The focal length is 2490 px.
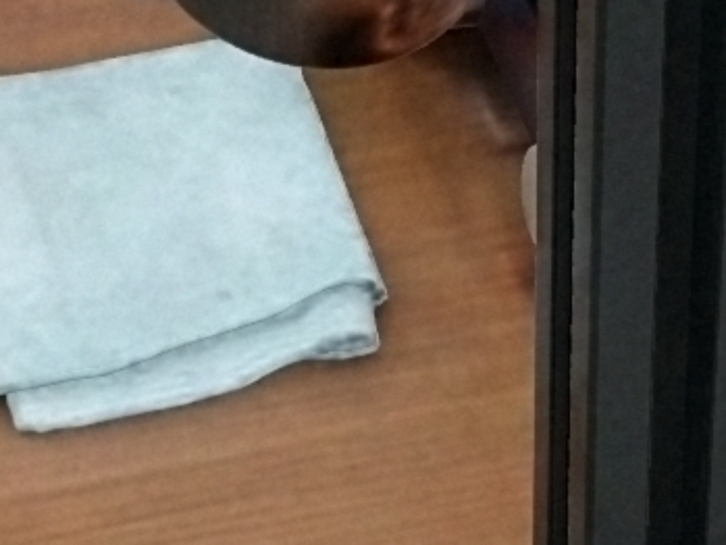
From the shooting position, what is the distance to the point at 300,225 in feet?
2.048

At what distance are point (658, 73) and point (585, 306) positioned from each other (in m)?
0.027

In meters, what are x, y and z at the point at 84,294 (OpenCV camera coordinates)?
(-0.067, 0.005, 0.607)

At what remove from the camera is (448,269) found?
628 mm

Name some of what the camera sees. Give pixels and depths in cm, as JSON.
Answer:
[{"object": "blue cloth", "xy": [221, 256], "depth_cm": 61.8}]

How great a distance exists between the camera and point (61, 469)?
22.87 inches

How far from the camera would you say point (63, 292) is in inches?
23.91

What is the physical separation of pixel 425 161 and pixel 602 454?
1.318 ft

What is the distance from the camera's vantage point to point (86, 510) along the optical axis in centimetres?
57.3

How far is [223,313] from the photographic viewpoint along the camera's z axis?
0.605 meters

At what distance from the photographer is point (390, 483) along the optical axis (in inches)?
22.95

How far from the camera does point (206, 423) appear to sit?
59.2cm

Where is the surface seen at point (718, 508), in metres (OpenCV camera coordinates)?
(0.037, 0.025, 0.262)
